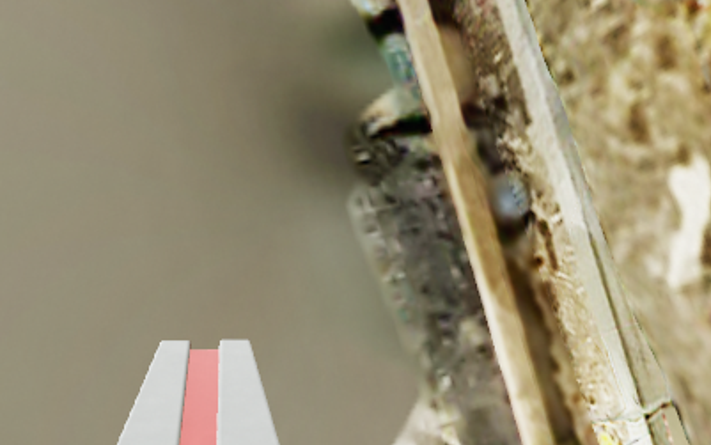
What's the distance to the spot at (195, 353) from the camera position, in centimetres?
It's roughly 13.8 centimetres from the lens.
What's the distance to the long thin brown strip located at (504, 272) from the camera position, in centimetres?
It's roughly 144.8 centimetres from the lens.
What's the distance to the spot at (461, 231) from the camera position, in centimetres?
It's roughly 151.6 centimetres from the lens.
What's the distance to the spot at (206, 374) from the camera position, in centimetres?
It's roughly 13.1 centimetres from the lens.
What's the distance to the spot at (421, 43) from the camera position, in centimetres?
It's roughly 152.7 centimetres from the lens.
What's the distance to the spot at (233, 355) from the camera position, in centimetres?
It's roughly 13.6 centimetres from the lens.
